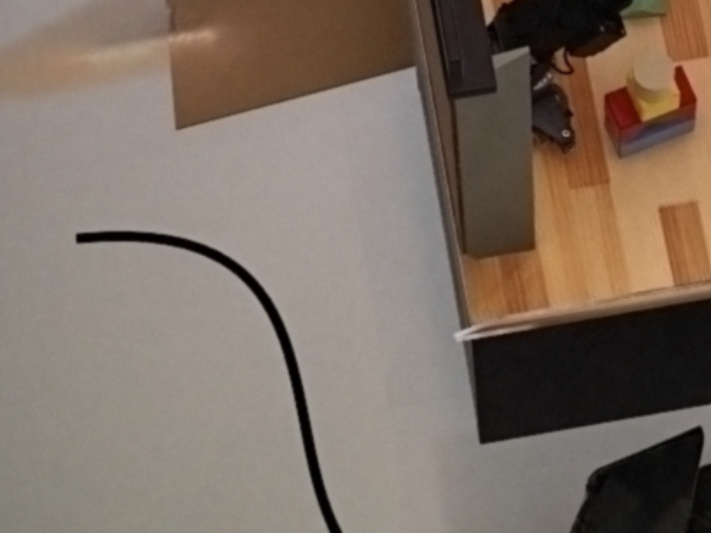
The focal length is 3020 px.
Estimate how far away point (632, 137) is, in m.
2.16
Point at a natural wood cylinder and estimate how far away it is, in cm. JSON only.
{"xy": [647, 78], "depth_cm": 208.7}
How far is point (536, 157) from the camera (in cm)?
218.9
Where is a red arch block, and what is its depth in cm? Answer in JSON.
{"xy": [622, 104], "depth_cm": 214.2}
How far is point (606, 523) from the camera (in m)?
2.07
